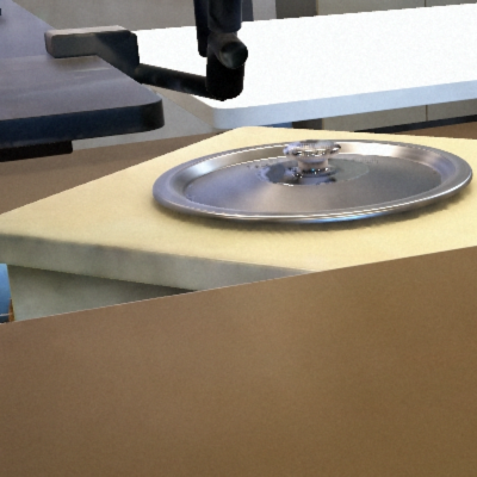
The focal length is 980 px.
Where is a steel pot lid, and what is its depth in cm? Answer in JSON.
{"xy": [361, 178], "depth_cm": 29.5}
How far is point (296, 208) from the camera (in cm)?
27.5
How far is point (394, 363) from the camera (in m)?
0.150
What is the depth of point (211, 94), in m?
0.822
